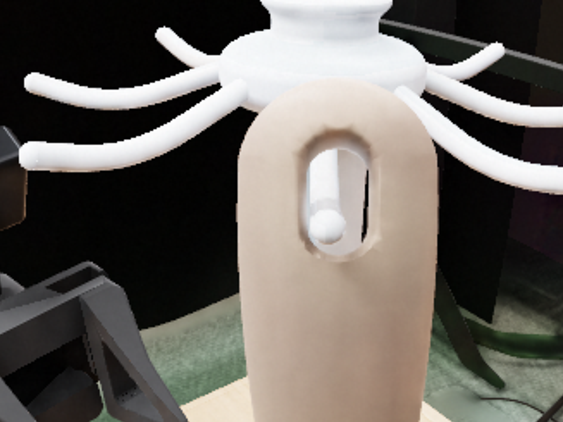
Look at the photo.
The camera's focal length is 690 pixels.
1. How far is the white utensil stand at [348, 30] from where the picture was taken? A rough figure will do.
0.11 m
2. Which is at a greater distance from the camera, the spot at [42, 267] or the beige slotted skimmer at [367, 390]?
The spot at [42, 267]
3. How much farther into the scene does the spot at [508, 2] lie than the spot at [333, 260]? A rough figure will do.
1.38 m
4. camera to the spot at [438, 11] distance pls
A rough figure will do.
1.42 m
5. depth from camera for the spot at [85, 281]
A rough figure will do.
0.32 m
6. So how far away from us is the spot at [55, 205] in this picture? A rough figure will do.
1.31 m
